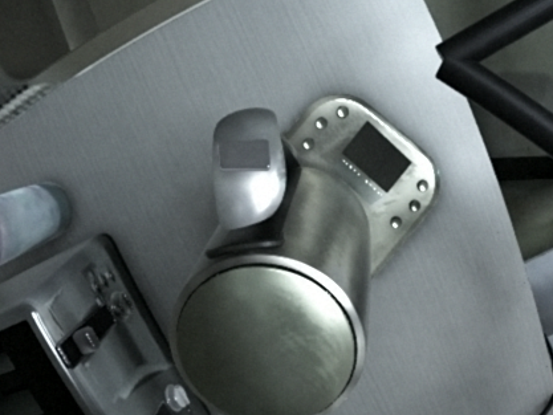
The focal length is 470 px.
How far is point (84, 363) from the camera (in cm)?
37.5
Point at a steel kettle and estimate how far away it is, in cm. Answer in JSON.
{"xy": [285, 271], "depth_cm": 24.6}
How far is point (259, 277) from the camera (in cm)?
24.5
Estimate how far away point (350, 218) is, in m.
0.370
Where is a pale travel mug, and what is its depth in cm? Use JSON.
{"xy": [1, 228], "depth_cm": 37.7}
